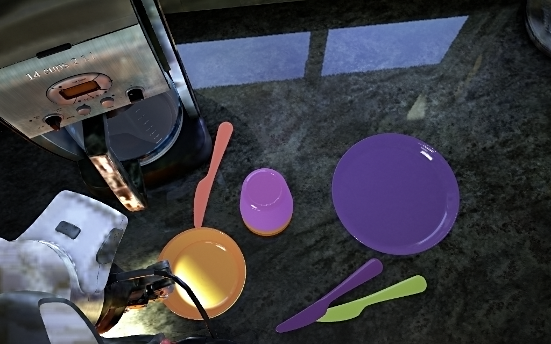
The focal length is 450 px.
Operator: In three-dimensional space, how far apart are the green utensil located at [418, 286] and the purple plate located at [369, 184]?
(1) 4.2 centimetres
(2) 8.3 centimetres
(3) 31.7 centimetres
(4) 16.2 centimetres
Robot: (4)
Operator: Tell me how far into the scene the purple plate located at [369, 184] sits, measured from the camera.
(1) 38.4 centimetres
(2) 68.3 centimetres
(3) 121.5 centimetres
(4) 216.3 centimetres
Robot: (2)
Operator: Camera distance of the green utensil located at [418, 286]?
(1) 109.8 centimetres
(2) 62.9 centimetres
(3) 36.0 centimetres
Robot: (2)
